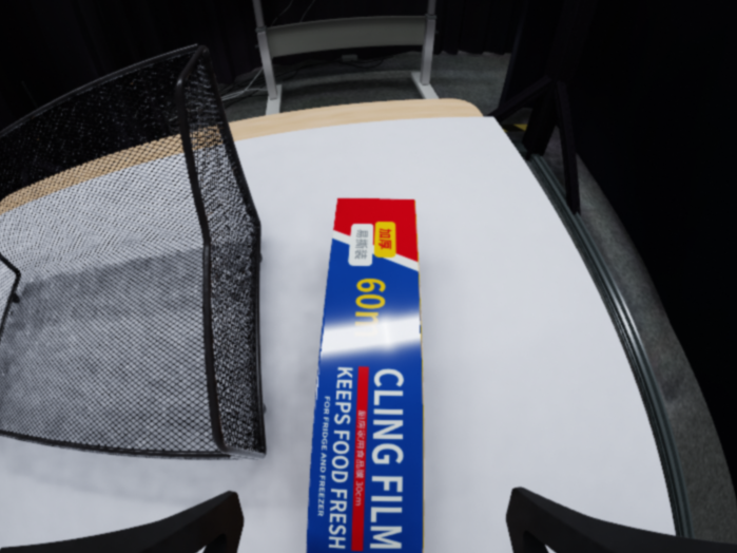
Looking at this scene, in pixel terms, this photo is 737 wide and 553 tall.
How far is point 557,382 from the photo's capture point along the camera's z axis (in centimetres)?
20.4

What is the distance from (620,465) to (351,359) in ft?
0.64

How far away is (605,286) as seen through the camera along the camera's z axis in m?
0.94

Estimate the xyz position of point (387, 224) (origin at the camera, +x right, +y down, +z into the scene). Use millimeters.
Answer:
(11, -31, 207)

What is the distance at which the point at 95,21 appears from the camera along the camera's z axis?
0.81 m

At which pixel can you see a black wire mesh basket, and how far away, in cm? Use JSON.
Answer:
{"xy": [244, 189], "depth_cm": 22.7}

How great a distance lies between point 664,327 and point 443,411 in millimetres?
1183

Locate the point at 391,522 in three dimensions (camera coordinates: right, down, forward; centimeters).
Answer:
(0.9, 10.4, 12.3)

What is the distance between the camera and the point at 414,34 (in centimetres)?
132.9

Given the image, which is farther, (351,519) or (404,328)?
(404,328)

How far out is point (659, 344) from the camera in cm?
85.8

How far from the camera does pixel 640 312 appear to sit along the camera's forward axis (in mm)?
922

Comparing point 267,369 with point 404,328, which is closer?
point 404,328

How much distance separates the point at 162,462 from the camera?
17.8cm

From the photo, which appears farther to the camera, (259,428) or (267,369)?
(267,369)

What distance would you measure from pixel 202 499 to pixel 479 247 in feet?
0.86

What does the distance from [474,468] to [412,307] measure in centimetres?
10.5

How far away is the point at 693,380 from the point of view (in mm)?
778
